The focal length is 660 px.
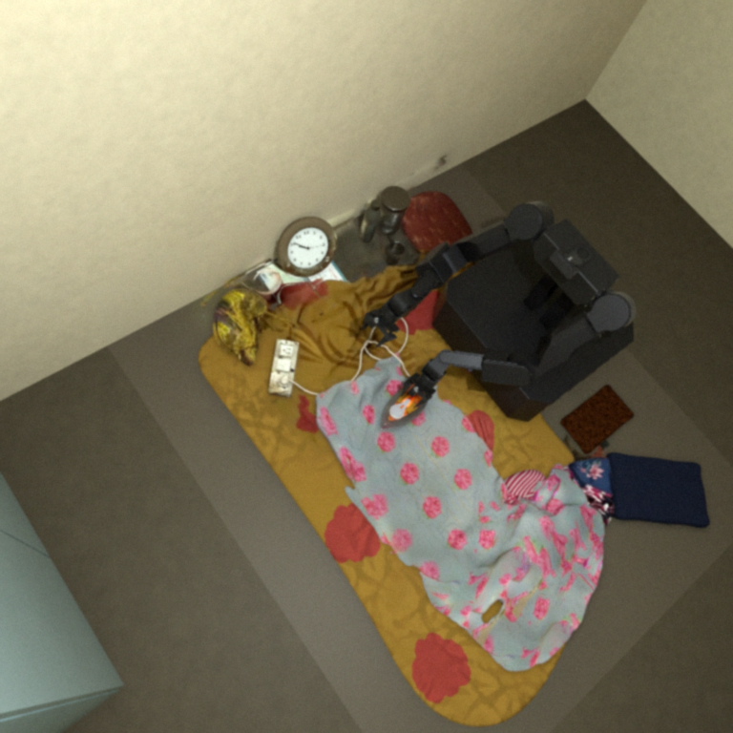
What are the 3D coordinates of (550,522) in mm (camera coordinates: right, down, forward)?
(652, 553, 2325)

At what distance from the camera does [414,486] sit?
241.7 cm

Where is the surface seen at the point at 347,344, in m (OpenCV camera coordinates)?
(-0.074, -0.089, 2.608)

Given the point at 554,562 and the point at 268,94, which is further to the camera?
the point at 554,562

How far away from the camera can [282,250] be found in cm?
256.3

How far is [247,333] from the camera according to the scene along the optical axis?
2507 millimetres

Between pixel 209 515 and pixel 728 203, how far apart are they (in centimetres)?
273.6

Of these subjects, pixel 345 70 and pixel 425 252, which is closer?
pixel 345 70

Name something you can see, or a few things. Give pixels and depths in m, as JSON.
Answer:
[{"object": "grey floral cloth", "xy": [443, 522], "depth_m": 2.382}, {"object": "white power strip", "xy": [285, 362], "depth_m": 2.473}, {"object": "brown round clock", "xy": [311, 236], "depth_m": 2.601}, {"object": "navy cloth", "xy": [634, 487], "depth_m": 2.548}, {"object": "rust brown mat", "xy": [592, 429], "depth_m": 2.649}]

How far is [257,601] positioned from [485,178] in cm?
212.5

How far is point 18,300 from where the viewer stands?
1.908 metres

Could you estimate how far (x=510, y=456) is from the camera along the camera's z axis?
99.91 inches

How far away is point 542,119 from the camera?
3.314 m

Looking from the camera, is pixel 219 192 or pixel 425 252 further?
pixel 425 252

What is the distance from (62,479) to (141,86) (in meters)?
1.331

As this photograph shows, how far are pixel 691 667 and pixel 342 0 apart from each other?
2.460 meters

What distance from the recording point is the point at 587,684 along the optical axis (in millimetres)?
2253

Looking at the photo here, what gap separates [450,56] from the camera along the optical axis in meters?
2.297
